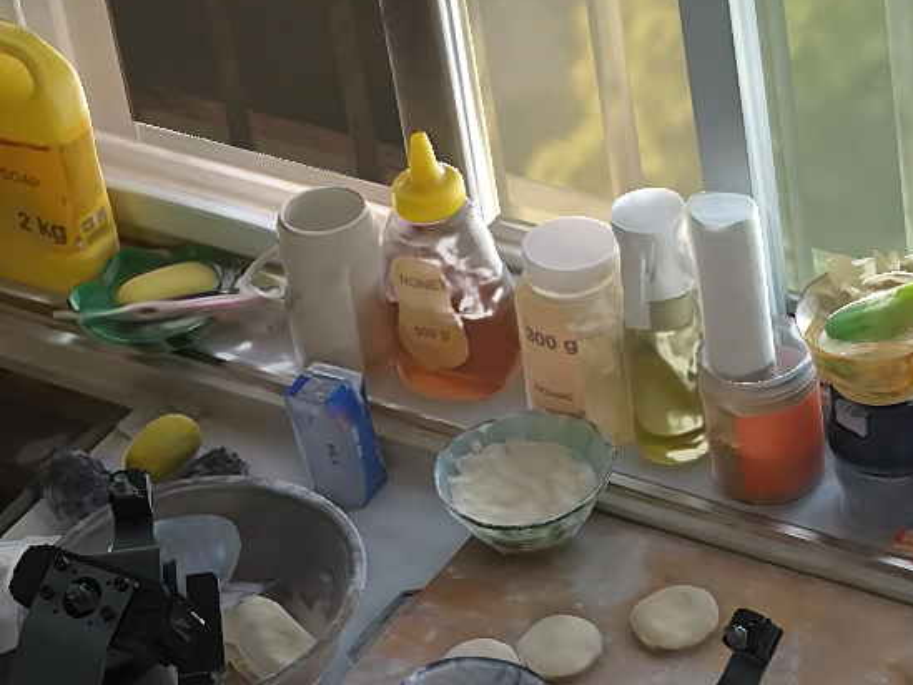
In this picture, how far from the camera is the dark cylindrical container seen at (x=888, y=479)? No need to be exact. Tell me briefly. Estimated at 2.6 m.
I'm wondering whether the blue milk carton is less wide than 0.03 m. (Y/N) N
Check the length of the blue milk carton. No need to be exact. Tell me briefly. It comes to about 0.1 m.
